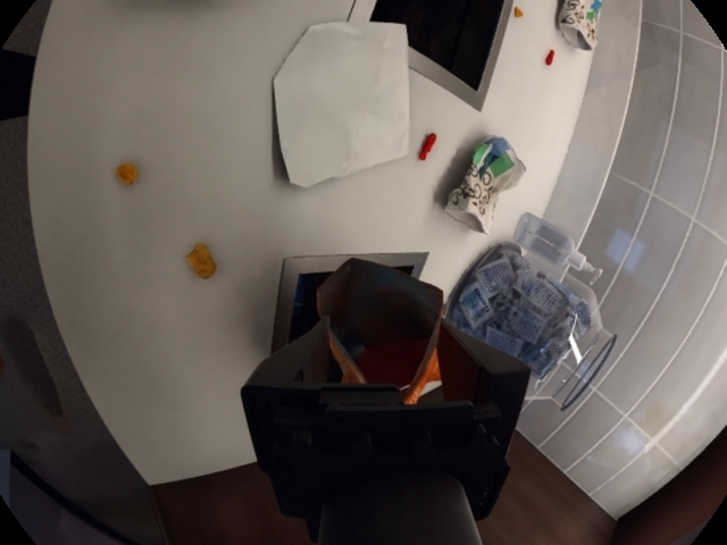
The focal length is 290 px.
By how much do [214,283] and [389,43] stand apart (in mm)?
234

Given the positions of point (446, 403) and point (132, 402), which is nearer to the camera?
point (446, 403)

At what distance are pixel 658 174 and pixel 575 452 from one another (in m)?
0.626

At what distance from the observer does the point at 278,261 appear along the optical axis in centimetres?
23.8

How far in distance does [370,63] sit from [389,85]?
0.086 feet

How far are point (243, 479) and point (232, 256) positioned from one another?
1.260 ft

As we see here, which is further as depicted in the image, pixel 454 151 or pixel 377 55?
pixel 454 151

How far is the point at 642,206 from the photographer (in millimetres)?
370

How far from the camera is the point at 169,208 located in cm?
16.3

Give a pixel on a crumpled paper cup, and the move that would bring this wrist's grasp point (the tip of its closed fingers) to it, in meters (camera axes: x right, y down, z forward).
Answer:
(499, 161), offset (0.134, -0.152, 0.097)

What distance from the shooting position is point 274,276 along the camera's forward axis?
0.797 feet

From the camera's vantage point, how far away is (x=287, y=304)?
26.7cm

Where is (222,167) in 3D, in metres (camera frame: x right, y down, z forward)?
(-0.094, -0.070, 0.171)

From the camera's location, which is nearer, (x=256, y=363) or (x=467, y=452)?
(x=467, y=452)

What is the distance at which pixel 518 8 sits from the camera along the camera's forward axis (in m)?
0.217

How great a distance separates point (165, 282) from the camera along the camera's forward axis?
185 mm

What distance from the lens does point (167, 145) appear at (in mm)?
142

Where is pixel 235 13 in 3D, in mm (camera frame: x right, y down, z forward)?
(-78, -158, 117)

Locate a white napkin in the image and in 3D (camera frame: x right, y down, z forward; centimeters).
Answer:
(334, 63), at (-2.0, -14.8, 17.0)
